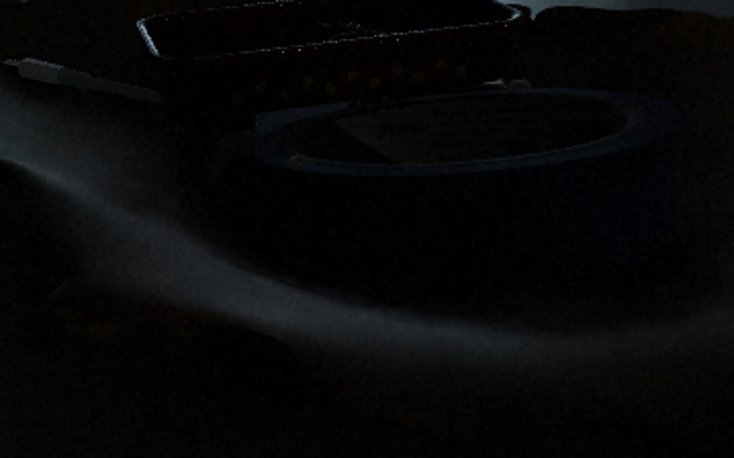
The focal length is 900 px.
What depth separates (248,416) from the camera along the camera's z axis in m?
0.17

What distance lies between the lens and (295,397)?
176 millimetres

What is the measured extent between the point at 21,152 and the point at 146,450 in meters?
0.08

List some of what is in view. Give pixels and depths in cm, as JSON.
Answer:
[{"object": "white cable adapter", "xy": [27, 68], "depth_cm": 28.6}]

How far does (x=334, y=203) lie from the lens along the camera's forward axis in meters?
0.18

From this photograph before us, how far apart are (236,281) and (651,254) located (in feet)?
0.29

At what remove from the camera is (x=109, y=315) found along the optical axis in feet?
0.39

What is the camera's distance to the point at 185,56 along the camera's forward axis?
0.26m

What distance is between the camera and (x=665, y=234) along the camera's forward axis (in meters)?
0.19

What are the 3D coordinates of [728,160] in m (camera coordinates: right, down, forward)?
(0.086, -0.016, 0.228)

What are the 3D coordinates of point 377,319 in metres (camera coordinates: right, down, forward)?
(0.001, 0.014, 0.134)

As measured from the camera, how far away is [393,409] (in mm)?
100

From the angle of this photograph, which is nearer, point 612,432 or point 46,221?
point 612,432

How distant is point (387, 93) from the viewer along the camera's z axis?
0.24 m

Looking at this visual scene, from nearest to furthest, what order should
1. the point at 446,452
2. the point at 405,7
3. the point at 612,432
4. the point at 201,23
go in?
the point at 612,432 → the point at 446,452 → the point at 201,23 → the point at 405,7

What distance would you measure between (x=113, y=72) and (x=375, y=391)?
0.767 ft

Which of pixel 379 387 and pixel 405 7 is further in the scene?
pixel 405 7

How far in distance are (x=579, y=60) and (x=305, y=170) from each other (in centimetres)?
14.2
